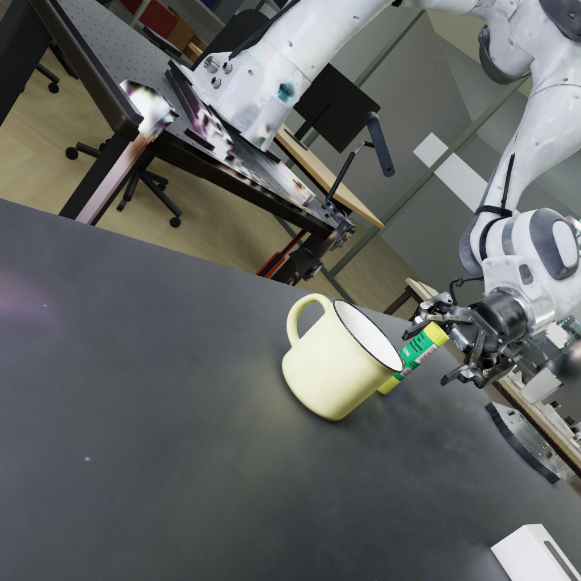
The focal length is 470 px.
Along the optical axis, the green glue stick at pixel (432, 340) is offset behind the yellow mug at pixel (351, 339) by 17.5 centimetres.
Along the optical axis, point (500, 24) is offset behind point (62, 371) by 55.9 centimetres.
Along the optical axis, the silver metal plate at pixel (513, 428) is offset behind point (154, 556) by 74.4 centimetres.
